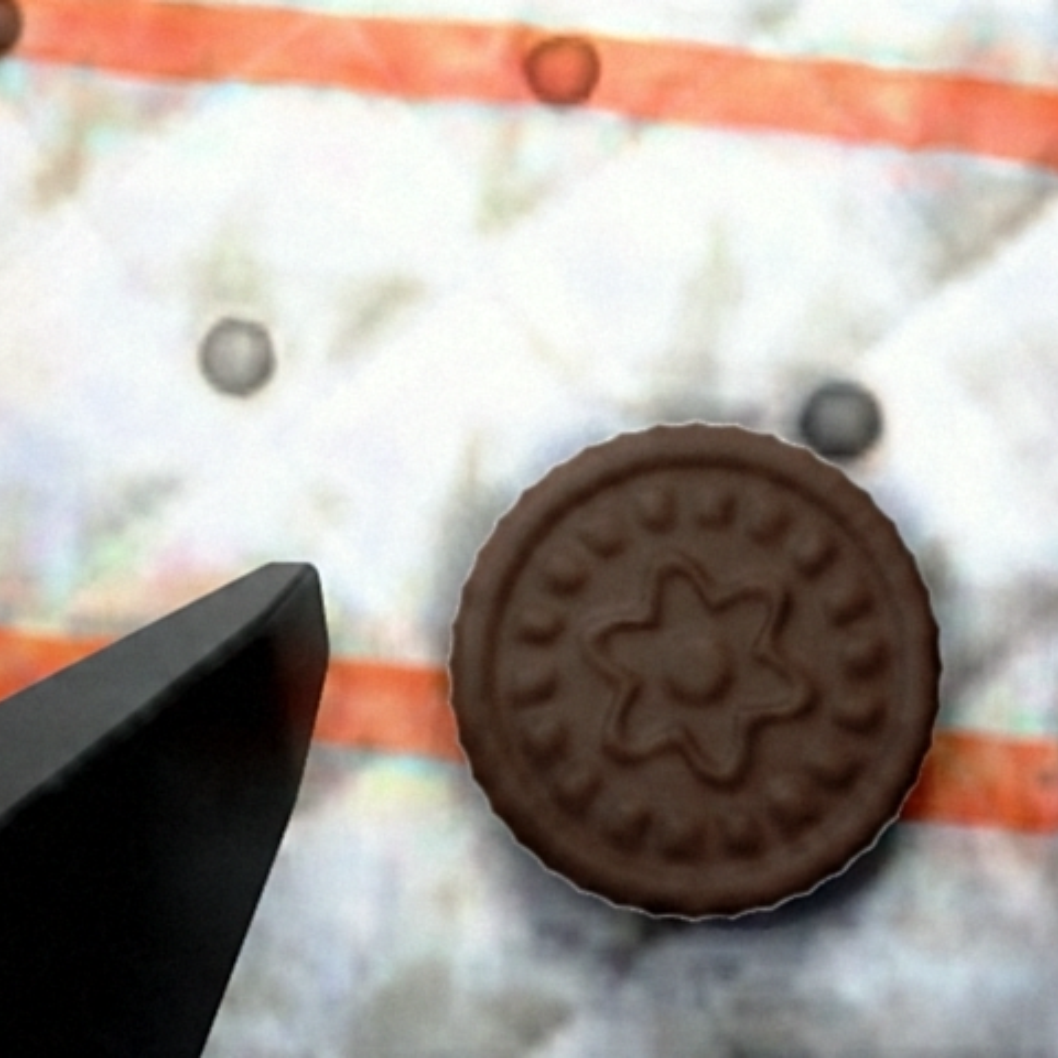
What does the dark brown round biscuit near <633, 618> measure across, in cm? 4.7 cm.
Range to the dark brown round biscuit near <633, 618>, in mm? 119 mm.
